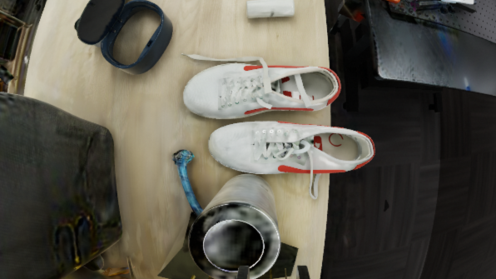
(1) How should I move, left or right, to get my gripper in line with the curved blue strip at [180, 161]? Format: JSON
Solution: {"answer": "left"}
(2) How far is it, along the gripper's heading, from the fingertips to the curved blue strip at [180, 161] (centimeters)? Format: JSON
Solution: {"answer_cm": 19.4}
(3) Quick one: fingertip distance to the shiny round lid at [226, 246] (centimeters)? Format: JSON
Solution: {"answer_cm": 7.3}
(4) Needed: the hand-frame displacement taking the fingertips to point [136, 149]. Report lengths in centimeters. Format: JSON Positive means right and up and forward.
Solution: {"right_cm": -23.8, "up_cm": 7.0, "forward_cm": 21.5}
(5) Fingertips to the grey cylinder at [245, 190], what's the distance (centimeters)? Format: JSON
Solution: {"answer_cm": 11.6}
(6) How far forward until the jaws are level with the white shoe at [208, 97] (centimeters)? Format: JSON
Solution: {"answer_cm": 17.7}
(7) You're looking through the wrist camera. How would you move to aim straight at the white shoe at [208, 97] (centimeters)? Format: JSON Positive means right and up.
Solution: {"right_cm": -8.9, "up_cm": 15.5}
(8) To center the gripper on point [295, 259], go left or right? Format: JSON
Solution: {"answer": "right"}
